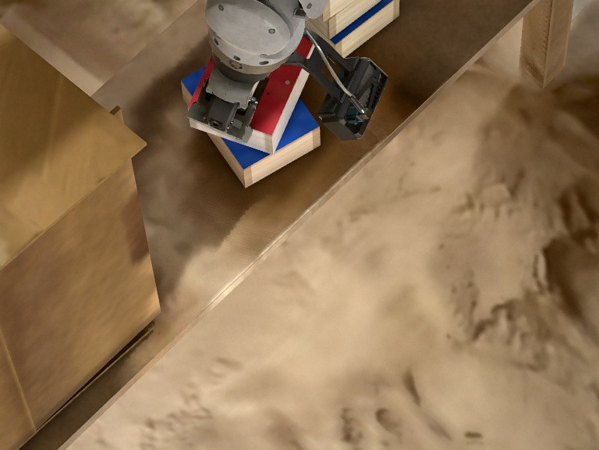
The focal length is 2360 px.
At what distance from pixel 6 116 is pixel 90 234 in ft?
0.51

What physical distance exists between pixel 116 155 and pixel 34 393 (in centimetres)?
33.6

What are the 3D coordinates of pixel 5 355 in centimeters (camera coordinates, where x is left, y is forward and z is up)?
(23.9, 191.2, -10.5)

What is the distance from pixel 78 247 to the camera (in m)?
1.88

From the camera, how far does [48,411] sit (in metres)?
2.06

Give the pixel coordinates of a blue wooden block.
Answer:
(246, 161)

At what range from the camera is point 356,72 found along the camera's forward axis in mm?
2037

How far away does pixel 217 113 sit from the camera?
2.04 metres

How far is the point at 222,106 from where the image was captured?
2.04 m

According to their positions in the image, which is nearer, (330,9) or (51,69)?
(51,69)

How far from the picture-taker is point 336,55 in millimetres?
2020

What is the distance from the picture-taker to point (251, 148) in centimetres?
215.2

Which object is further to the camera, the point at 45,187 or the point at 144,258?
the point at 144,258

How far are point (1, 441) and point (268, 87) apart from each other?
1.314 ft

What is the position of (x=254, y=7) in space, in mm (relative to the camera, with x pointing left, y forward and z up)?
(35, 1853, 171)

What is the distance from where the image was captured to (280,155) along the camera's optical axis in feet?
7.10

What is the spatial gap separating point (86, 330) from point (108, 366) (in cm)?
9.3

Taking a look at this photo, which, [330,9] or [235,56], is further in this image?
[330,9]
